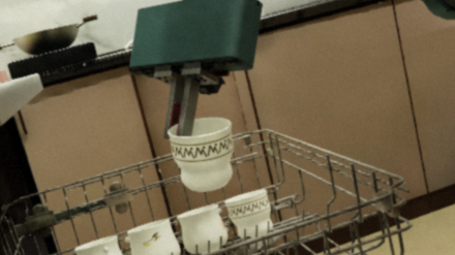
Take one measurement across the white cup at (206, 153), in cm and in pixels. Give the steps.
True size ≈ 6.1 cm
Opposite edges: (174, 159), (232, 149)
Apparent size = √((232 − 174)² + (159 − 149)²) = 59 px
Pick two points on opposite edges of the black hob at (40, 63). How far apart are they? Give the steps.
True size ≈ 29.7 cm
Opposite edges: (9, 71), (96, 49)
Apparent size = √((96 − 9)² + (71 − 49)²) = 90 px
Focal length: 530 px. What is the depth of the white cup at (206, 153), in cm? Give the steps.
Depth = focal length × true size ÷ apparent size = 530 × 6.1 ÷ 59 = 54.8 cm
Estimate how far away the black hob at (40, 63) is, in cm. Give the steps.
Depth = focal length × true size ÷ apparent size = 530 × 29.7 ÷ 90 = 174.9 cm
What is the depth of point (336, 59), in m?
1.763
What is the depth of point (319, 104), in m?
1.765
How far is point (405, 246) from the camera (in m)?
1.724
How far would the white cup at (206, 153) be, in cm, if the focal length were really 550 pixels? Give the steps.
Depth = focal length × true size ÷ apparent size = 550 × 6.1 ÷ 59 = 56.9 cm
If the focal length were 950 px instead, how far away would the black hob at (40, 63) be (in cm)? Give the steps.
Depth = focal length × true size ÷ apparent size = 950 × 29.7 ÷ 90 = 313.5 cm
